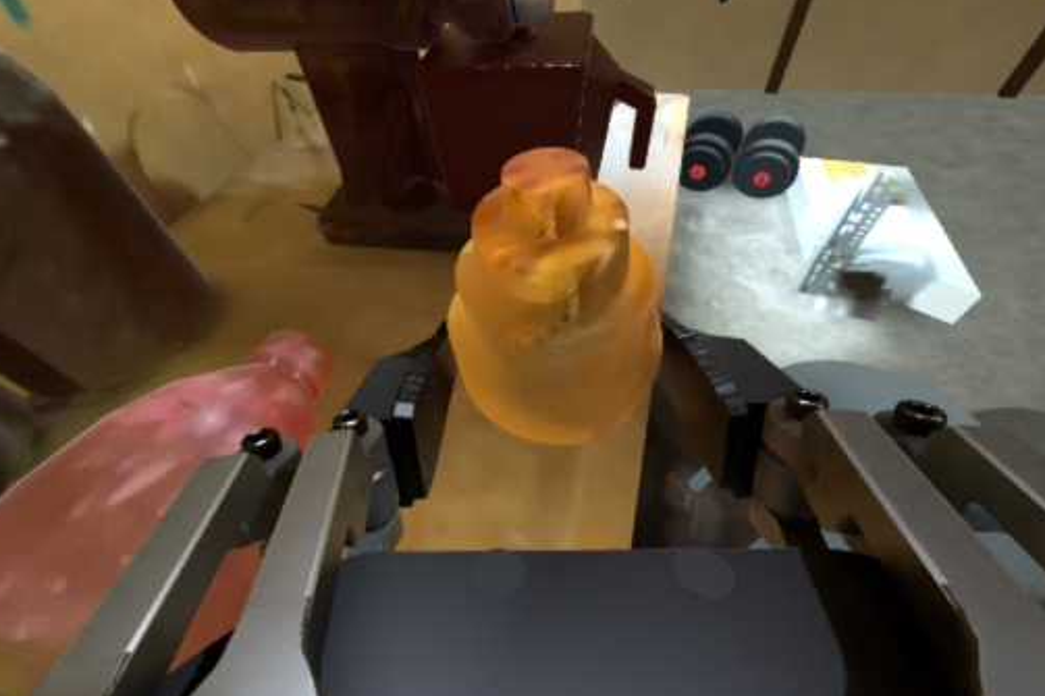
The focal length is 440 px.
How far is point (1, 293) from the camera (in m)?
0.21
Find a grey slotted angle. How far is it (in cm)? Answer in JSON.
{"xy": [846, 304], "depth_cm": 116.4}
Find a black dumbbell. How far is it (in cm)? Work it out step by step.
Position in the image: (775, 154)
Opposite edges: (754, 196), (786, 116)
Span in the image = √((786 - 754)² + (196 - 116)²) = 86 px
Actual span ≈ 30.4 cm
Depth = focal length × actual span / span in the image = 440 × 30.4 / 86 = 155.5 cm
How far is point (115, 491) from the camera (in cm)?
13.3
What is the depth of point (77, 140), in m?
0.23
